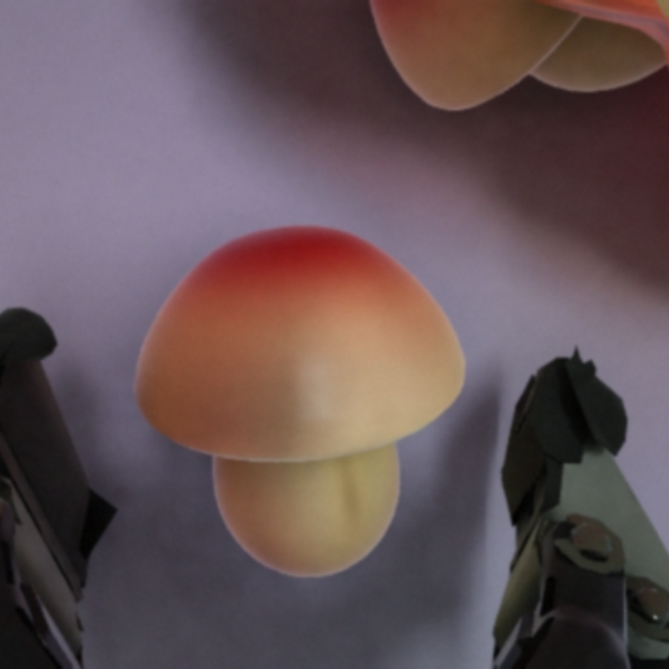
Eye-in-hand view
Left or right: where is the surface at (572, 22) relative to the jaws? Right.
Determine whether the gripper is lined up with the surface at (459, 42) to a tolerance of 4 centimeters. Nope.
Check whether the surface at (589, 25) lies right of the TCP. Yep.
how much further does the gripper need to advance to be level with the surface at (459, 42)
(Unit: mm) 20 millimeters.
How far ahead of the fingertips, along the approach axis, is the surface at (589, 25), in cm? 3.0 centimeters.
